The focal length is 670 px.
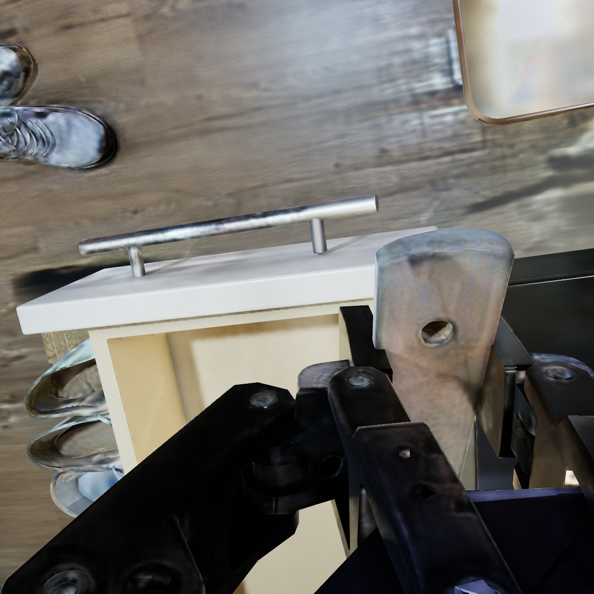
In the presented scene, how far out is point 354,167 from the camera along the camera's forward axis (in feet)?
3.788

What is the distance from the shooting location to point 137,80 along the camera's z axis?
120.8 cm

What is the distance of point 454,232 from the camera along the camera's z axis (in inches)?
5.16

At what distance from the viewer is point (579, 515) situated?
0.304 feet

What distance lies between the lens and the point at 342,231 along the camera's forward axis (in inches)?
46.77

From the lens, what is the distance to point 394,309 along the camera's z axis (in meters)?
0.135

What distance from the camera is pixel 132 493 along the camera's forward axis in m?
0.095

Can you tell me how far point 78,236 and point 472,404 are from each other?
1.263 m

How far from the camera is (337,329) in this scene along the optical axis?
1.497 feet

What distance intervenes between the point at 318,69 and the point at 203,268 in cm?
79.2

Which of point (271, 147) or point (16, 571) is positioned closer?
point (16, 571)

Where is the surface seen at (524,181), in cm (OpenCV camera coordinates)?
(37.2, -18.8, 109.5)

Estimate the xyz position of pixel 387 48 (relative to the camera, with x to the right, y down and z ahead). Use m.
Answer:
(0.147, -0.405, 1.094)

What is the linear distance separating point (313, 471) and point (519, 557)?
4.4 centimetres

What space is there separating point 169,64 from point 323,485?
1.176 metres

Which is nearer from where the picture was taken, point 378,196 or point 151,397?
point 151,397

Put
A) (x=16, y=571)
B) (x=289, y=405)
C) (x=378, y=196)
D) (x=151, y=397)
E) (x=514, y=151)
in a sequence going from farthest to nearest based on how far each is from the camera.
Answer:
1. (x=378, y=196)
2. (x=514, y=151)
3. (x=151, y=397)
4. (x=289, y=405)
5. (x=16, y=571)
